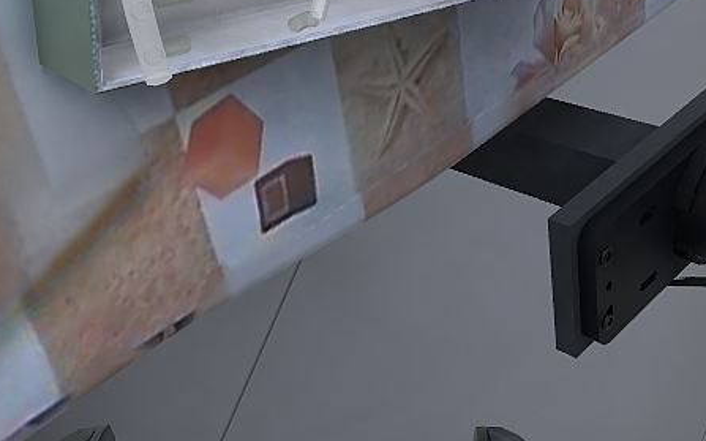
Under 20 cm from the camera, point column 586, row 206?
No
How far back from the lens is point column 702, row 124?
52.8 cm
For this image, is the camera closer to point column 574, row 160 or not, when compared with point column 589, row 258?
No
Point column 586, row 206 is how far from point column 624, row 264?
4.0 cm
